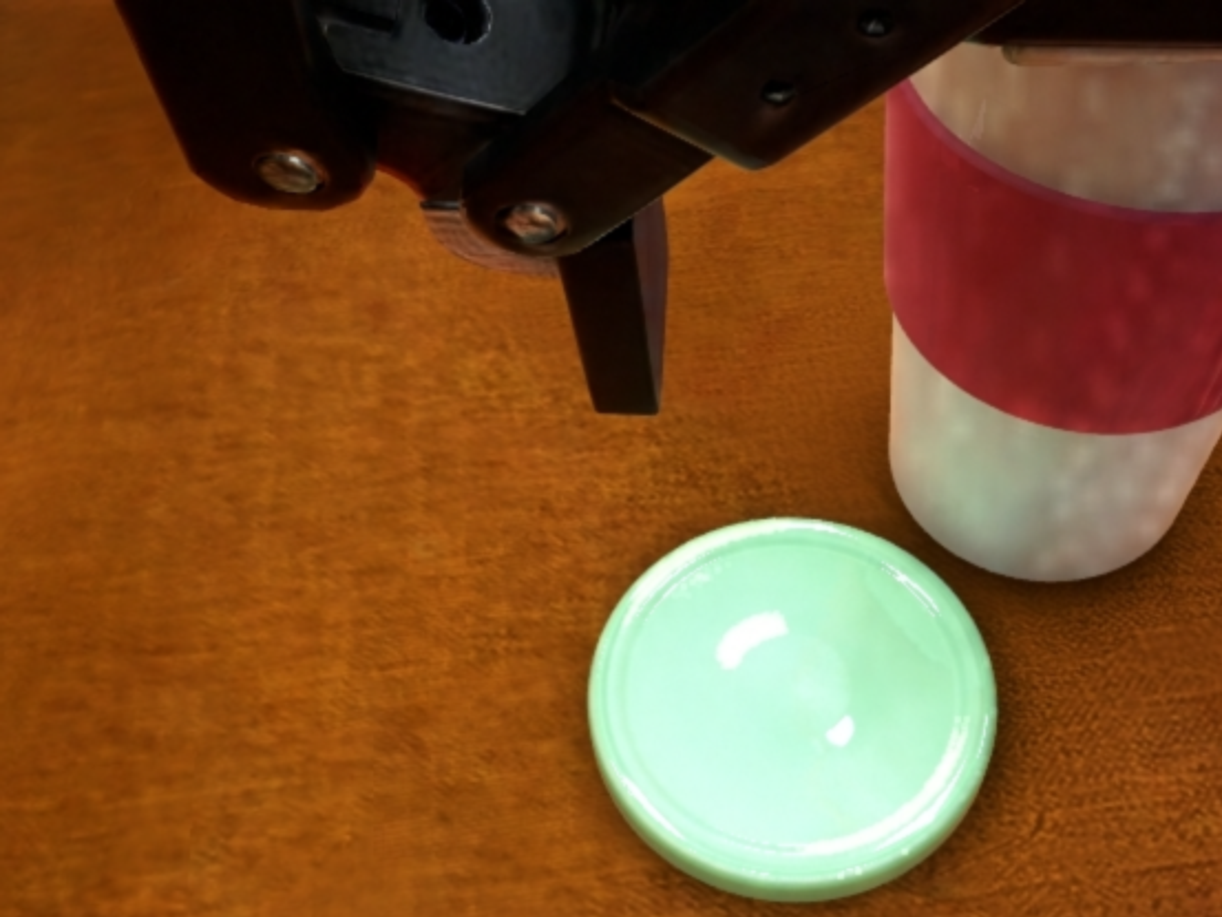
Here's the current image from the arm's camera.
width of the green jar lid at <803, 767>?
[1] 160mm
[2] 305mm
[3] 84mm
3
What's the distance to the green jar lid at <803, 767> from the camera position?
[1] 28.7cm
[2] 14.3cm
1
